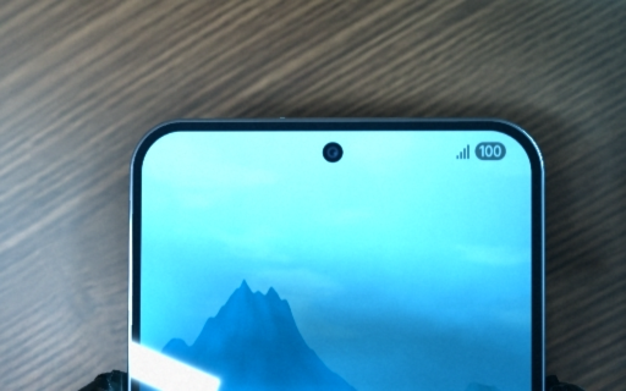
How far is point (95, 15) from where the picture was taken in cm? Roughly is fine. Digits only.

11

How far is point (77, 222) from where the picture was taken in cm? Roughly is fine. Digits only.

12

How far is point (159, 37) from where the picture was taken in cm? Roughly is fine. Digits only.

11

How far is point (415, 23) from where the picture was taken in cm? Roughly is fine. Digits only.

11

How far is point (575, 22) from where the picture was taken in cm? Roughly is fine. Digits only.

11

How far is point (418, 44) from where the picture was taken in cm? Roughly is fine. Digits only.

11

